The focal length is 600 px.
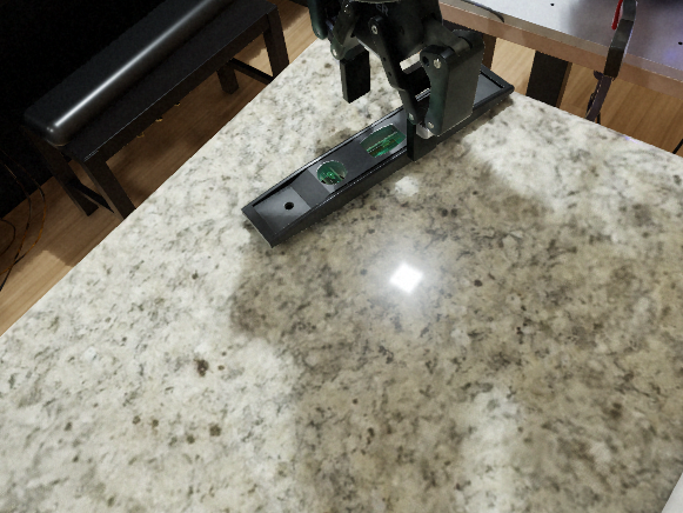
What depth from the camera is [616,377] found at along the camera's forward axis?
13.56 inches

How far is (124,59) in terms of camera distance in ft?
4.088

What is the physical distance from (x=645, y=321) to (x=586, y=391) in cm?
6.1

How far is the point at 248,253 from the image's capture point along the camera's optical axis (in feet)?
1.360

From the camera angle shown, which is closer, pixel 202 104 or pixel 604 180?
pixel 604 180

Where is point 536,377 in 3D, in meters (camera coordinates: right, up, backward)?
(0.115, -0.071, -0.349)

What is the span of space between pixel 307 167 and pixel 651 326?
0.814 feet

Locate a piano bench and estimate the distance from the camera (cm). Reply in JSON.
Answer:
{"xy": [74, 79], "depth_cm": 122.6}

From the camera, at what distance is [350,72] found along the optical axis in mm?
423

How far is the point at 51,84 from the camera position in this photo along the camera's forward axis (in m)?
1.225

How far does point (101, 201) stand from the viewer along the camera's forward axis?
1.412 metres

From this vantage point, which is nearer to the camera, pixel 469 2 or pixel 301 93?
pixel 301 93

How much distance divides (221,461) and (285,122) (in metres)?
0.265

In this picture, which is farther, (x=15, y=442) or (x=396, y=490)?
(x=15, y=442)

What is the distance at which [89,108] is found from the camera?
119.8 centimetres

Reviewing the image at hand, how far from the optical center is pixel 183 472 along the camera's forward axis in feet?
1.110

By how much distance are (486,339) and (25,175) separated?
1.507 metres

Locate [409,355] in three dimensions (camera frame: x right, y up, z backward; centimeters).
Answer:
(4.2, -6.1, -36.3)
